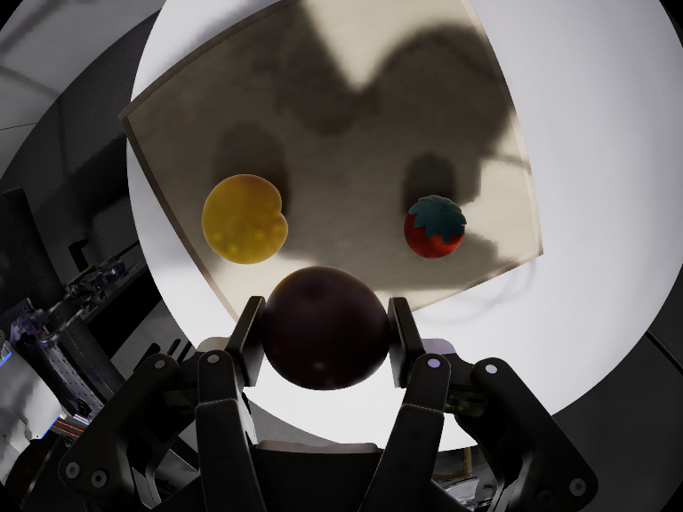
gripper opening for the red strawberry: 41 millimetres
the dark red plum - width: 49 millimetres
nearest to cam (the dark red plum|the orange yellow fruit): the dark red plum
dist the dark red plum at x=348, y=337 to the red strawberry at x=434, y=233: 107 millimetres
